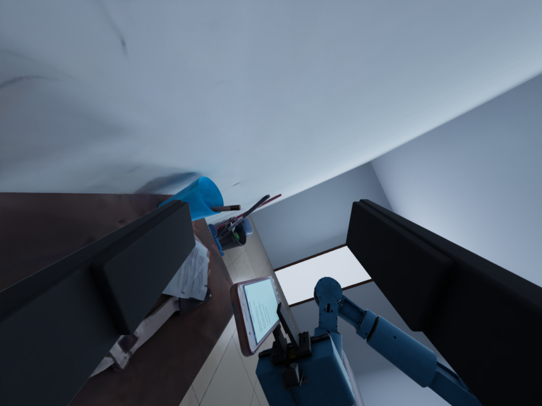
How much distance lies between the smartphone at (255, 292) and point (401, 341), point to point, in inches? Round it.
17 inches.
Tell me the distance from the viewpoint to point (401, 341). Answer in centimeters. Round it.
41 centimeters.
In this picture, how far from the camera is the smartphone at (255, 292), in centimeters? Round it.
25 centimeters.
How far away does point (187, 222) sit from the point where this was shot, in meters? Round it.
0.07 meters.
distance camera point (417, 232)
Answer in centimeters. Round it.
5 centimeters.
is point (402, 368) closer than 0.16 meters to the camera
No.
